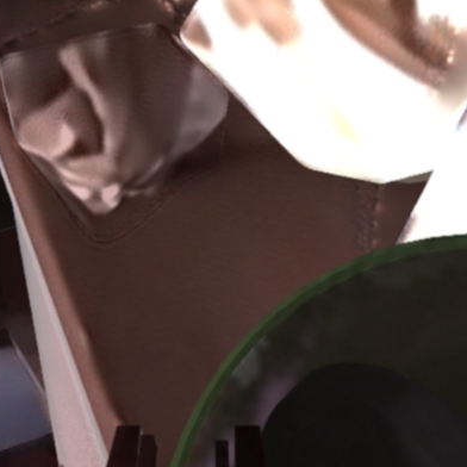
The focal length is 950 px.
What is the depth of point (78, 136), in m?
0.354
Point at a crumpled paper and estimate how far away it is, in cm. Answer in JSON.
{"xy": [117, 135], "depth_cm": 35.1}
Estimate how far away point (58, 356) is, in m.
0.718
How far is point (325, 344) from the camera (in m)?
0.172
